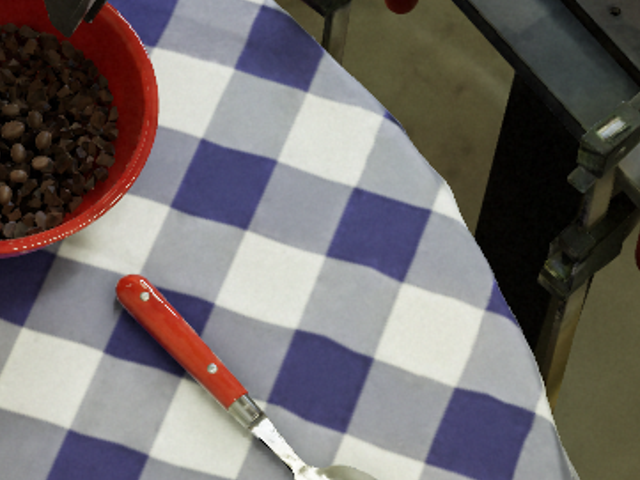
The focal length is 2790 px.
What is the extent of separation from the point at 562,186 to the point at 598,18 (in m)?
0.23

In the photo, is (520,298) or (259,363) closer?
(259,363)

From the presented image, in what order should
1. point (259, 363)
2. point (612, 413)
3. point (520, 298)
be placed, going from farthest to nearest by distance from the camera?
point (612, 413), point (520, 298), point (259, 363)

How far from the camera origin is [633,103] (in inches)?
53.81

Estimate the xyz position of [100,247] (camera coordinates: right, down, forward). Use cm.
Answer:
(-10.9, 0.4, 138.2)

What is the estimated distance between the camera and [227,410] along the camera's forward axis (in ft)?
4.39

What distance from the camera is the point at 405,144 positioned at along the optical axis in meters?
1.42

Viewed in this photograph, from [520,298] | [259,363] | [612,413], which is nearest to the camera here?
[259,363]

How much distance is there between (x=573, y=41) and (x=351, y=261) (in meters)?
0.17

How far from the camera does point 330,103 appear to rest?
142.9 cm

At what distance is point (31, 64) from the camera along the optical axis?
55.35 inches

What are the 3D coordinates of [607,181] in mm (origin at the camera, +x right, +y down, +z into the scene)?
(143, -29, 1394)

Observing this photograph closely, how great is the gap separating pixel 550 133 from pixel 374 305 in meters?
0.28

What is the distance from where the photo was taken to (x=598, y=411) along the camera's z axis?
218.1 centimetres

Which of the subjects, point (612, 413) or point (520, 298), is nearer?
point (520, 298)

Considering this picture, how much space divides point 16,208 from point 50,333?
6.8cm

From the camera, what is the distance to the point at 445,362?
1365 millimetres

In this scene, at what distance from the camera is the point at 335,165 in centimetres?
141.3

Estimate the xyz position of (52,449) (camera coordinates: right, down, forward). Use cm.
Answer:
(-12.8, 10.0, 133.0)

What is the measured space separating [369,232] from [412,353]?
0.07 m

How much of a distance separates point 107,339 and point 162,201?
0.268ft

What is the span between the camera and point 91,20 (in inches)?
52.40
